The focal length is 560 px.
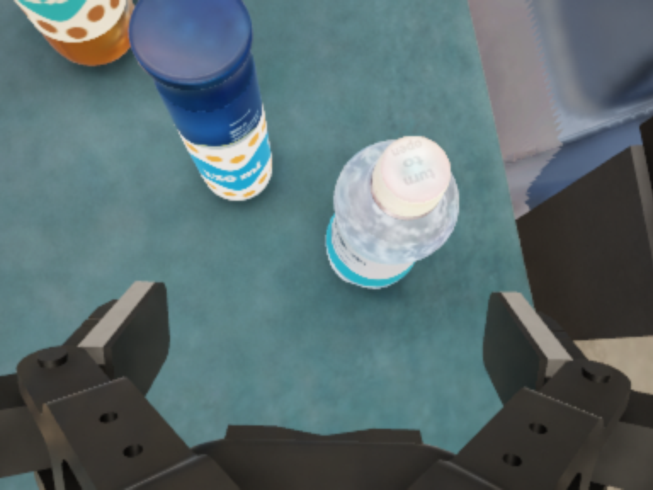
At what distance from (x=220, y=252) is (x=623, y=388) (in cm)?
30.8

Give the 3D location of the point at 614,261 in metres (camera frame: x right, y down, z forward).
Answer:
(0.231, 0.013, 0.441)

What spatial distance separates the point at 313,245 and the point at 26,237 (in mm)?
193

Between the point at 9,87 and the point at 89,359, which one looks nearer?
the point at 89,359

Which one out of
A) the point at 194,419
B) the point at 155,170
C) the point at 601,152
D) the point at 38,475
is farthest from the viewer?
the point at 601,152

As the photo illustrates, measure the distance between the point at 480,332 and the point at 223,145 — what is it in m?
0.213

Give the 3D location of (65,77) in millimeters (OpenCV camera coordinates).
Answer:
(-187, -120, 400)

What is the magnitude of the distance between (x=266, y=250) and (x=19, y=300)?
0.538ft

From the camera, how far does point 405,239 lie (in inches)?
9.76

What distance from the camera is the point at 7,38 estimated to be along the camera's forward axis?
404mm

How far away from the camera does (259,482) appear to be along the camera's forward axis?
0.077 m

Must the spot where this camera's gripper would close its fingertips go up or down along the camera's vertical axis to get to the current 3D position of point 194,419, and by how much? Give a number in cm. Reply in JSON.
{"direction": "down", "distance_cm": 9.4}

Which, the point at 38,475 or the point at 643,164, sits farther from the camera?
the point at 643,164

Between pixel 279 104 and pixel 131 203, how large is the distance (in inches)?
4.93

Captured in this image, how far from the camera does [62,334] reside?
365mm

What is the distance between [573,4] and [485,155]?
0.871ft

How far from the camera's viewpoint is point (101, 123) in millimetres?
394

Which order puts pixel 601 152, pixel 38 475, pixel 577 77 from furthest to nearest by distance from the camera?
pixel 601 152 → pixel 577 77 → pixel 38 475

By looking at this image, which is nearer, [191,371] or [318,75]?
[191,371]

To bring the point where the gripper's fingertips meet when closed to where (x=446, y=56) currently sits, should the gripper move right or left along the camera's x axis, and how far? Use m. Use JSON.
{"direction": "right", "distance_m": 0.090}

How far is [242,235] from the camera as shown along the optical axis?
0.383 m

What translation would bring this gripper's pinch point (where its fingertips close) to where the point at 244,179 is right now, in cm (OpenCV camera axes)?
(-5.1, -5.8, 18.7)

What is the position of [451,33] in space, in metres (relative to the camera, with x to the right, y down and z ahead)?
(0.095, -0.161, 0.421)

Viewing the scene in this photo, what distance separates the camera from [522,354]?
12.0cm

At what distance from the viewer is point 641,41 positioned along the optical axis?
0.464 m

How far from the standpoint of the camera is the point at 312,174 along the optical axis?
0.394 meters

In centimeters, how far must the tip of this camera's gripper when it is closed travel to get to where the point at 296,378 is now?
22.3
